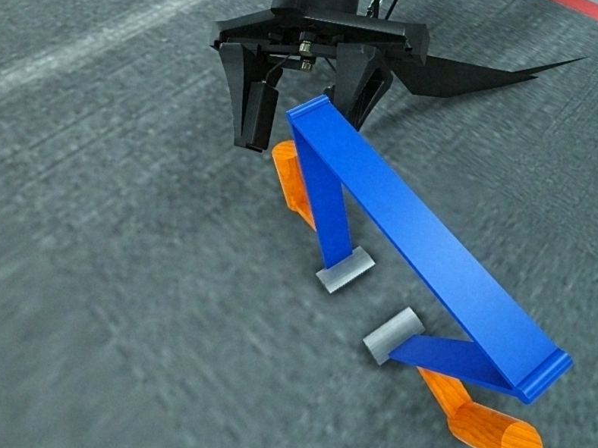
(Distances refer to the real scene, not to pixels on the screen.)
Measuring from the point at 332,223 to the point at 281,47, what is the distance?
0.436 ft

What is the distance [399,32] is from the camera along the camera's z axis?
231 millimetres

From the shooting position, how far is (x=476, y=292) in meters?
0.156

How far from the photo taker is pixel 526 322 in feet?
0.492

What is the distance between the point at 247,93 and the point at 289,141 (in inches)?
1.81

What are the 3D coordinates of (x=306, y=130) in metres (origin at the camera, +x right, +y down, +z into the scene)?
(0.004, -0.049, 0.198)

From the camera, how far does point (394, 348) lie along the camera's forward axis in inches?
10.67

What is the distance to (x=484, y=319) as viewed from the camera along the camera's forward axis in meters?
0.151

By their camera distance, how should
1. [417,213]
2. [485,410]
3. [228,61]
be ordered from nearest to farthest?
[417,213], [485,410], [228,61]

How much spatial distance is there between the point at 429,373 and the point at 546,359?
0.099 m

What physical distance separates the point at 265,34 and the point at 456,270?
0.711 feet

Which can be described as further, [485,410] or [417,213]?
[485,410]

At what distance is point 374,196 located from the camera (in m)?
0.178

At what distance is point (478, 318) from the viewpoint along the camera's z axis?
0.497 feet

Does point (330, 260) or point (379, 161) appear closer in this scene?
point (379, 161)

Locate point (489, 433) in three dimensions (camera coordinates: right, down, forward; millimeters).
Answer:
(95, 104, 197)

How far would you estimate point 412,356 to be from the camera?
23.7 cm

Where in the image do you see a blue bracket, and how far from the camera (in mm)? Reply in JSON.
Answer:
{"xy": [510, 352], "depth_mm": 145}
